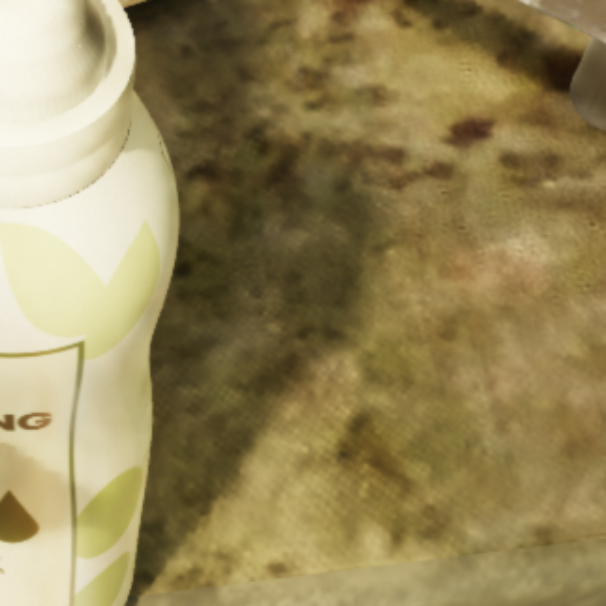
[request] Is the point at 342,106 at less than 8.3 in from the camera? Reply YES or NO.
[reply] NO.
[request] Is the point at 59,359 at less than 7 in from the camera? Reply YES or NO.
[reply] NO.
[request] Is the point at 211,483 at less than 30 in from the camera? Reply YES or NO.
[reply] YES.
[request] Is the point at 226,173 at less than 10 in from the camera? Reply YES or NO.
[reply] NO.
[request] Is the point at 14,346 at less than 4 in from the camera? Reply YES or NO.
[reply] NO.
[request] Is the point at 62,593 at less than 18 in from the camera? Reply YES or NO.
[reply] YES.
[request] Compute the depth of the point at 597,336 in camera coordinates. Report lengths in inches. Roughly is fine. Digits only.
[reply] 17
